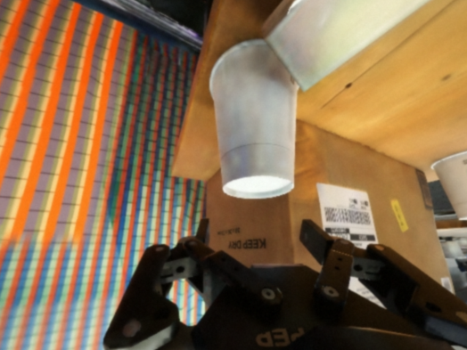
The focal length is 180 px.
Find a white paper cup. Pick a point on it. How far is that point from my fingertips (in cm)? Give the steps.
Where the fingertips would meet: pixel (253, 222), depth: about 17.3 cm
White paper cup: pixel (268, 157), depth: about 13.0 cm
Ahead = object depth - fingertip depth = 13.0 - 17.3 = -4.3 cm
Right of the fingertips: about 0.6 cm
Down from the fingertips: about -5.1 cm
Straight-line distance = sqrt(ahead^2 + right^2 + down^2) = sqrt((-4.3)^2 + 0.6^2 + (-5.1)^2) = 6.7 cm
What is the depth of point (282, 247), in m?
0.193
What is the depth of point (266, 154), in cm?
13.0
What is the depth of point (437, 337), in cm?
7.0
